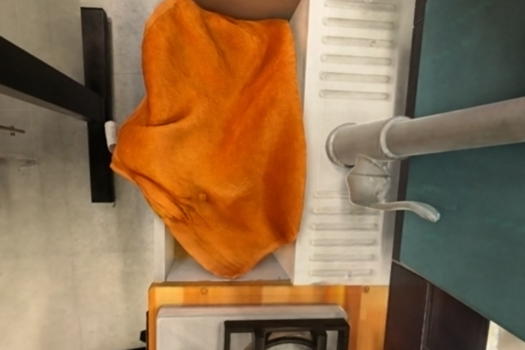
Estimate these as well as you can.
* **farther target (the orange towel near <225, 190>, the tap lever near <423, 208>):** the orange towel
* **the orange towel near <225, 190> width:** 8.9 in
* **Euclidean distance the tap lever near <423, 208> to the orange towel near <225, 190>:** 6.9 in
